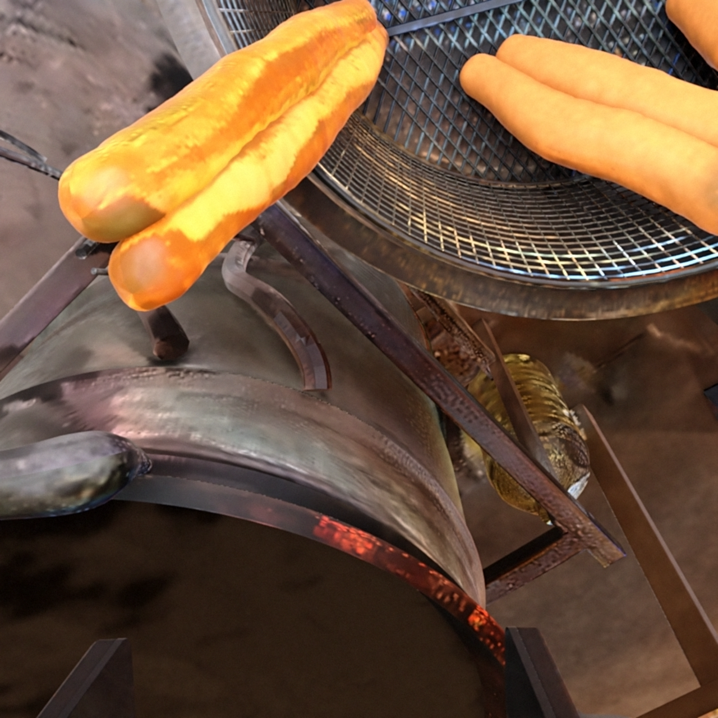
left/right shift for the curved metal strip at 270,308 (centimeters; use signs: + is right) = -7.3
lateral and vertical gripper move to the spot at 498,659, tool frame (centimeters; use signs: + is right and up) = [9.8, -16.3]
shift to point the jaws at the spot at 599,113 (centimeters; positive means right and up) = [15.1, 19.4]
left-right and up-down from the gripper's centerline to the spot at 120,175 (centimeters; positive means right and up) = [-6.3, 11.8]
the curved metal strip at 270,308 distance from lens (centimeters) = 56.0
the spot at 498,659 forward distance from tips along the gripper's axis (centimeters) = 28.9
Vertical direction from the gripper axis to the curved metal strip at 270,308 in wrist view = up
